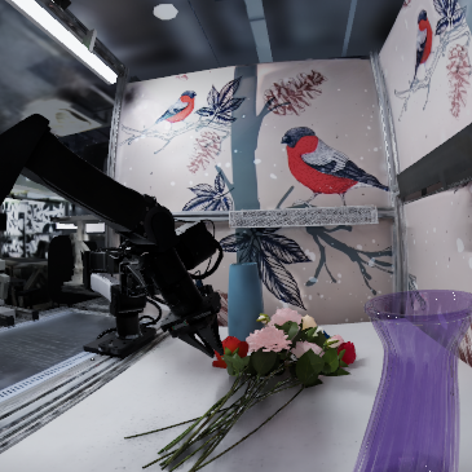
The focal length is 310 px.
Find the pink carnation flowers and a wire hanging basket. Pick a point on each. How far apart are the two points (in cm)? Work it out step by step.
Pink carnation flowers: at (273, 332), depth ≈ 51.5 cm
Wire hanging basket: at (232, 220), depth ≈ 92.9 cm
Offset across the image ≈ 22.3 cm
Depth offset = 92.9 - 51.5 = 41.4 cm
Distance = √(offset across the image² + depth offset²) = √(22.3² + 41.4²) = 47.0 cm
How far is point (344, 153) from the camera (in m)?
1.011
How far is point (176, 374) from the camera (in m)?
0.538
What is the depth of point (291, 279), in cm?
98.2
